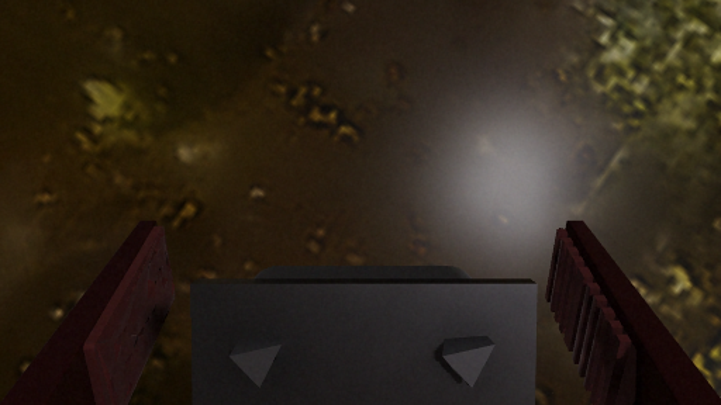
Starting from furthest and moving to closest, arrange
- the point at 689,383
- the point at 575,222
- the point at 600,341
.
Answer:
the point at 575,222
the point at 600,341
the point at 689,383

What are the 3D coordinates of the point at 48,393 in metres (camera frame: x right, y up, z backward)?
(-0.049, -0.030, -0.097)

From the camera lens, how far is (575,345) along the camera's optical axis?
13.2 cm

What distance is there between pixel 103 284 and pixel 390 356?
0.092 metres

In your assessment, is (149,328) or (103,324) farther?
(149,328)

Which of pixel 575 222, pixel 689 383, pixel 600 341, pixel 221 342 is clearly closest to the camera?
pixel 221 342

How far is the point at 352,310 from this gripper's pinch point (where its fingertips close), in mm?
103

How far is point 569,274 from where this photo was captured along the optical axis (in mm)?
136

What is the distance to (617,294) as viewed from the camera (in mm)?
120

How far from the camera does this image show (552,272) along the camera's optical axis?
0.148 metres

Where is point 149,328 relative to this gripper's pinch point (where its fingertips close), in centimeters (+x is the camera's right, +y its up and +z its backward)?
(-4.7, -1.3, 1.6)

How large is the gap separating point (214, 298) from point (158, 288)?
0.100m

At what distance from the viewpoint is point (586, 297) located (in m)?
0.126

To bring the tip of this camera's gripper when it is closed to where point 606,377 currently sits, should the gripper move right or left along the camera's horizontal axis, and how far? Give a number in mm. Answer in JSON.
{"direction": "right", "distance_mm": 46}

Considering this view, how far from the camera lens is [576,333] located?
13.1 cm

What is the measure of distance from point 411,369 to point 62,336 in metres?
0.084

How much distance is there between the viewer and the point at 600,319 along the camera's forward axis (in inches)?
4.66

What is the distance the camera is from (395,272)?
6.1 centimetres

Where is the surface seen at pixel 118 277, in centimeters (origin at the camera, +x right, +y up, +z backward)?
(-4.9, -1.5, -12.5)

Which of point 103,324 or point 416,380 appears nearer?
point 416,380

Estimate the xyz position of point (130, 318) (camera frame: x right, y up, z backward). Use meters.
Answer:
(-0.047, -0.024, -0.124)

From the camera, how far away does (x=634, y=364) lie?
10.8 centimetres

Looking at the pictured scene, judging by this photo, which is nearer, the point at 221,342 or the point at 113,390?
the point at 221,342

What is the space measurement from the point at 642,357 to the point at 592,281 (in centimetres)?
2.3
